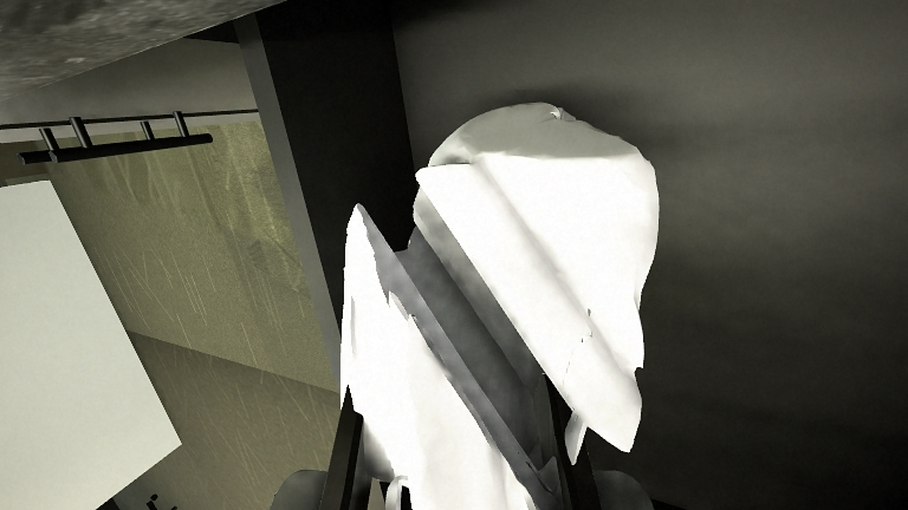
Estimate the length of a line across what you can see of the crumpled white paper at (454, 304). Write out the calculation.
Real size ~ 7.6 cm
Opposite edges: (344, 300), (638, 313)
Size in the image = sqrt((638 - 344)**2 + (313 - 300)**2) = 294 px
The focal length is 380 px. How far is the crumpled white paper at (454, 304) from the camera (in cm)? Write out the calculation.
Distance = focal length * real size / size in the image = 380 * 7.6 / 294 = 9.8 cm
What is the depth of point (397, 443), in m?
0.084
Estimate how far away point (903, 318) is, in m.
0.148
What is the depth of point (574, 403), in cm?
8.7
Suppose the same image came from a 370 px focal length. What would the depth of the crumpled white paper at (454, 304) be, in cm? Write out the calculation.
Distance = focal length * real size / size in the image = 370 * 7.6 / 294 = 9.6 cm
